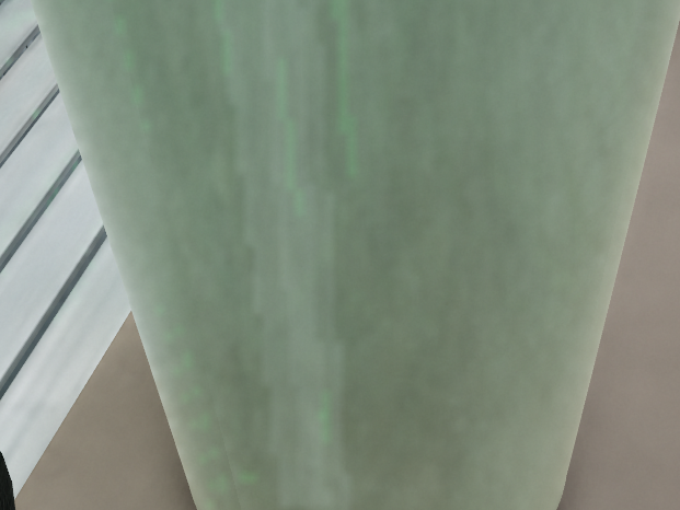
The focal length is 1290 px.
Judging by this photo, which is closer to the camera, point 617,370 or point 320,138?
point 320,138

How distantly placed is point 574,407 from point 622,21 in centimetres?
7.4

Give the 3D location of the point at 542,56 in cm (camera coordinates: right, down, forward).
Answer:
(2.0, -1.9, 12.7)

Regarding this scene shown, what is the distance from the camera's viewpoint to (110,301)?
0.461m

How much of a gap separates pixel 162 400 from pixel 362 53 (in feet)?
0.294

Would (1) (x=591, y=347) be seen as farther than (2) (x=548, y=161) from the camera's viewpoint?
Yes

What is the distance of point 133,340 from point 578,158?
130 millimetres

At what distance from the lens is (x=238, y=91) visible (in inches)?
4.96

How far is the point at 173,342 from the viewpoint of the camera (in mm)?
169

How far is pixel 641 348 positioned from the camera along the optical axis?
0.799 ft

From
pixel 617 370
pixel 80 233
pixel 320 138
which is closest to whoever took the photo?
pixel 320 138

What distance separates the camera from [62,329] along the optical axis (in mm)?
451

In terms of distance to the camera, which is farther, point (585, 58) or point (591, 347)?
point (591, 347)

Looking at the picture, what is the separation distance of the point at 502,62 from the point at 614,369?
0.127 metres

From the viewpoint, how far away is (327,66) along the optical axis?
122 mm

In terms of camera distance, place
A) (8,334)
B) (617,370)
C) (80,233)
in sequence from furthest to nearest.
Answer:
1. (80,233)
2. (8,334)
3. (617,370)

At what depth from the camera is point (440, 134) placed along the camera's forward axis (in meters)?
0.129

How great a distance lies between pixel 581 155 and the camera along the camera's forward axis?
0.142m

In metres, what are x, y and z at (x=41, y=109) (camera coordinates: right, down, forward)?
(-0.129, -0.063, 0.551)

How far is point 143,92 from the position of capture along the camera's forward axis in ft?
0.434

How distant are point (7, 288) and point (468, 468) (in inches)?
12.69

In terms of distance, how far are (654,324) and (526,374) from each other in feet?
0.288

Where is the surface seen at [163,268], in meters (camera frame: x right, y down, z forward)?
(-0.021, 0.002, 0.156)
